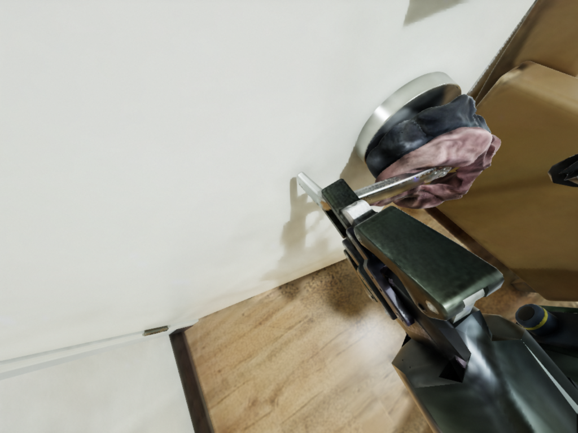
please estimate depth for the mauve scrunchie near column 480, row 143
(Unit: mm) 127 mm
Say the depth of point column 243, row 428. (Unit: mm) 844 mm
Is the distance from the camera to point column 432, row 212 smaller than the distance from the camera to point column 430, row 315? No
